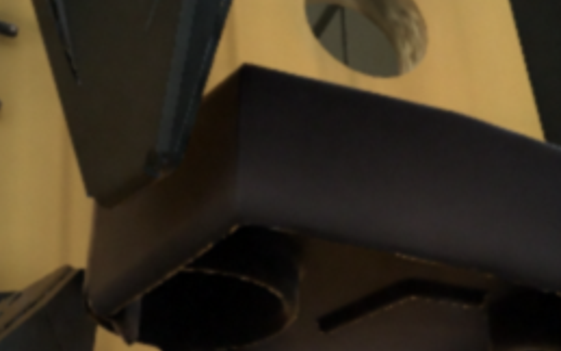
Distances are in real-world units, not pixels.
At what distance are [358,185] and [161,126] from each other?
0.80 inches

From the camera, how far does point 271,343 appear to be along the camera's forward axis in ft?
0.556

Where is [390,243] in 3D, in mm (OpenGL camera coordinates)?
(11, -7, -106)

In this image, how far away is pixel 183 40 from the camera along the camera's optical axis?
0.323 ft

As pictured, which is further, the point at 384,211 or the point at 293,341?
the point at 293,341

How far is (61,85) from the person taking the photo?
0.111m

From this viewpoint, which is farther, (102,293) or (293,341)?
(293,341)

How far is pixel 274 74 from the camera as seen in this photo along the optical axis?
111 millimetres

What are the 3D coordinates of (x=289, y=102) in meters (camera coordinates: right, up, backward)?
(0.001, 0.007, -0.109)

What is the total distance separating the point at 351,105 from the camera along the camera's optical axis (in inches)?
4.41

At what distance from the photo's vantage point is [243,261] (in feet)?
0.439

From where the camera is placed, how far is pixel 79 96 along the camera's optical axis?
0.109m

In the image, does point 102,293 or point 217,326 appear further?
point 217,326

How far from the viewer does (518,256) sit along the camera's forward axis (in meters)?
0.111

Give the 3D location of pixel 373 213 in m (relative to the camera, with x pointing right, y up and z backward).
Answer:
(0.009, -0.004, -0.106)

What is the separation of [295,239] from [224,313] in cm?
2.2

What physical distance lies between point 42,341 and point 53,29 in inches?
1.50

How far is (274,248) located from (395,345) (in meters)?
0.040

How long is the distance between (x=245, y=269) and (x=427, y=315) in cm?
3.8

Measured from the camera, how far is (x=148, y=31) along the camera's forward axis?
101mm
